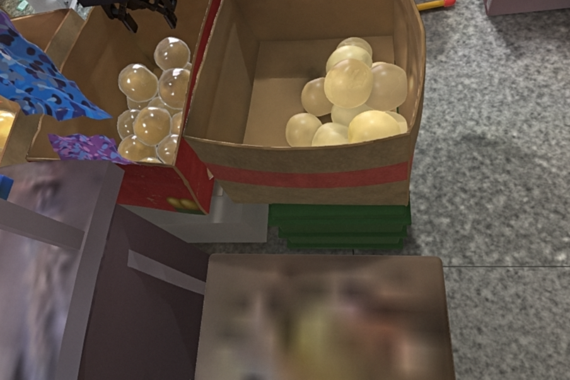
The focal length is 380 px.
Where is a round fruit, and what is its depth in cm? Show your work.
Location: (383, 93)
Opposite edges: (372, 85), (407, 91)
Size in the image = √((407 - 372)² + (91 - 85)²) = 36 px
True size ≈ 6.1 cm
Depth = focal length · true size / size in the image = 380 · 6.1 / 36 = 64.4 cm
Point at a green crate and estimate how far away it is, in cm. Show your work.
Location: (360, 228)
Opposite edges: (278, 231), (411, 220)
Size in the image = √((411 - 278)² + (231 - 220)²) = 133 px
True size ≈ 28.7 cm
Depth = focal length · true size / size in the image = 380 · 28.7 / 133 = 82.0 cm
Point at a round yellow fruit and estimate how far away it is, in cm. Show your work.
Location: (174, 57)
Opposite edges: (153, 55), (189, 51)
Size in the image = √((189 - 153)² + (55 - 51)²) = 36 px
True size ≈ 8.0 cm
Depth = focal length · true size / size in the image = 380 · 8.0 / 36 = 84.4 cm
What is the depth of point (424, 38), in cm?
59.4
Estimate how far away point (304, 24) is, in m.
0.836
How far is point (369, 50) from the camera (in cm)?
75.6
